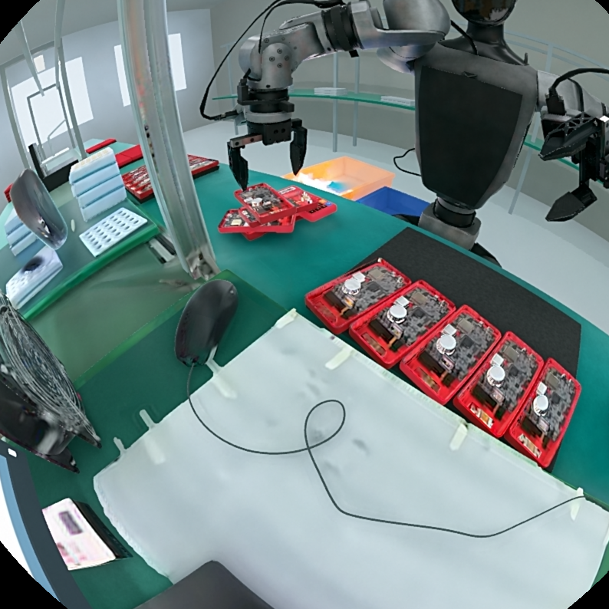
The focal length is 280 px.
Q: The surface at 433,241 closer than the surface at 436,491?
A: No.
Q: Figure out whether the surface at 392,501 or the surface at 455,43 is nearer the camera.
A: The surface at 392,501.
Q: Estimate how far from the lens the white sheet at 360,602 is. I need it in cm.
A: 11.2 centimeters.
